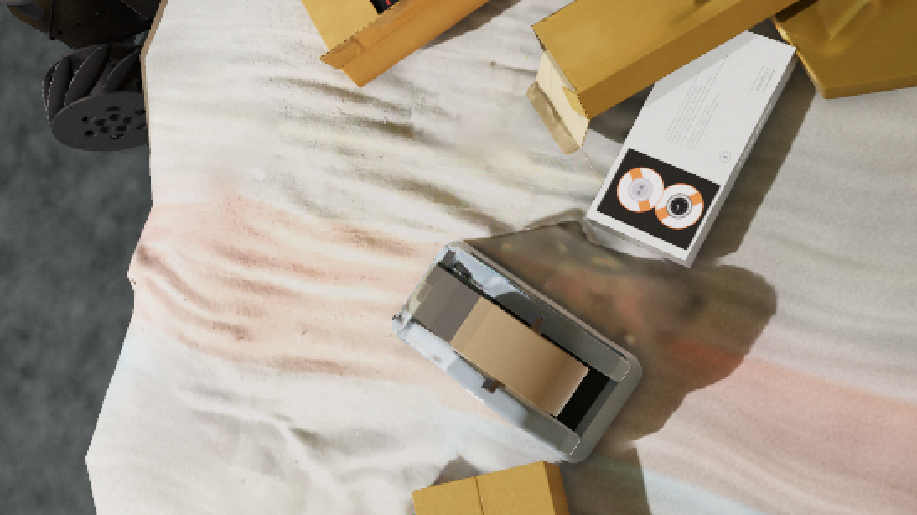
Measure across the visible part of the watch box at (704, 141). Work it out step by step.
Real size ≈ 9.7 cm
Endpoints: (641, 109), (744, 162)
Size in pixels = √((744 − 641)² + (162 − 109)²) = 116 px
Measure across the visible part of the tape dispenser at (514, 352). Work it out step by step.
Real size ≈ 9.1 cm
Endpoints: (477, 328), (574, 392)
Size in pixels = √((574 − 477)² + (392 − 328)²) = 116 px
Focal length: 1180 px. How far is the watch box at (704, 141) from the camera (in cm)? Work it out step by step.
Depth = focal length × real size / size in pixels = 1180 × 9.7 / 116 = 98.7 cm
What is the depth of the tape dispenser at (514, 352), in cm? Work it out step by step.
Depth = focal length × real size / size in pixels = 1180 × 9.1 / 116 = 92.6 cm
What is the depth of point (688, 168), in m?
0.991
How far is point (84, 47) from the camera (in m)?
1.616
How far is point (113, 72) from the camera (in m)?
1.606
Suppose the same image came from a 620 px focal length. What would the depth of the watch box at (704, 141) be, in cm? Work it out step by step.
Depth = focal length × real size / size in pixels = 620 × 9.7 / 116 = 51.8 cm
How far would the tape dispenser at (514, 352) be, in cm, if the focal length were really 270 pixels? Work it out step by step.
Depth = focal length × real size / size in pixels = 270 × 9.1 / 116 = 21.2 cm
